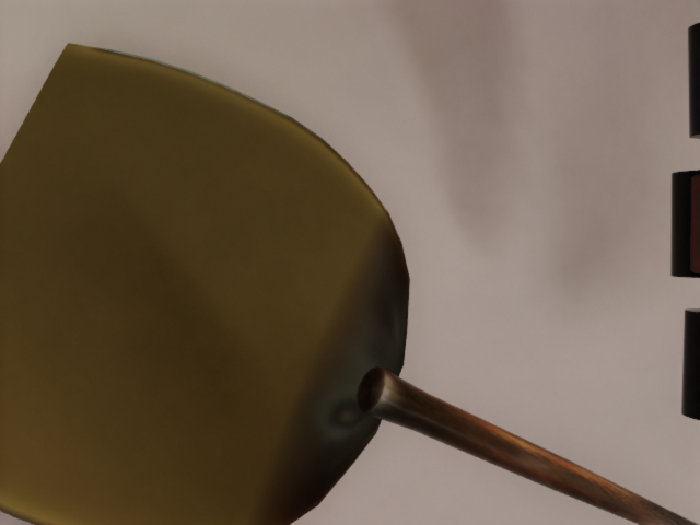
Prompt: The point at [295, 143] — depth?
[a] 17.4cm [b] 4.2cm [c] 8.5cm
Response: [a]

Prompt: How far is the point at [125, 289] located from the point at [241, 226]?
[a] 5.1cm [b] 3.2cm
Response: [b]

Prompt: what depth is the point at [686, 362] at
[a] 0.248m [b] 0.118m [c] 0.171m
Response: [c]

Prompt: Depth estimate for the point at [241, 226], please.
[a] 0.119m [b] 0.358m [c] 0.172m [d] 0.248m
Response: [c]

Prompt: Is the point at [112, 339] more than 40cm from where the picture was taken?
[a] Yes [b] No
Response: [b]

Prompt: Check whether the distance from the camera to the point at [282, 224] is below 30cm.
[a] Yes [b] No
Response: [a]

